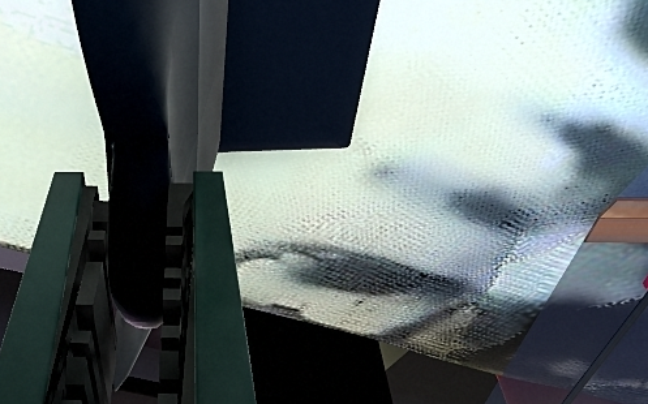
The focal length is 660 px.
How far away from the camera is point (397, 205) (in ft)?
0.81

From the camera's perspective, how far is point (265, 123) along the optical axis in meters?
0.20

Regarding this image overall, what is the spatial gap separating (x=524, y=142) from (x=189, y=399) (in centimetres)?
18.7

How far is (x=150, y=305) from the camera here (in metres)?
0.09

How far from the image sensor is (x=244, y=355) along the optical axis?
0.07 m

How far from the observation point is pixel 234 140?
20.5 centimetres

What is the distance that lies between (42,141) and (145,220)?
0.14 meters

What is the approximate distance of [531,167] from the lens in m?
0.24

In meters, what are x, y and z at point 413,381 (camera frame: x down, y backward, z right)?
(0.486, -1.950, 0.230)

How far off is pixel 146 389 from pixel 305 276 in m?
0.79

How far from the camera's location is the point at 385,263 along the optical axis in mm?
271

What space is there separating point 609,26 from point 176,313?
172 millimetres

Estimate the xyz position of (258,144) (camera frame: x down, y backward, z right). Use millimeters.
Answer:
(-18, -209, -21)

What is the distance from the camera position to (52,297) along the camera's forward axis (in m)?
0.07

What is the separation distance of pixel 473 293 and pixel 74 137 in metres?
0.17

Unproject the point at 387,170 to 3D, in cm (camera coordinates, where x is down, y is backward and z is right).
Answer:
(-1.1, -23.4, 2.0)

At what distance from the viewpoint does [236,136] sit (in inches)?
8.02
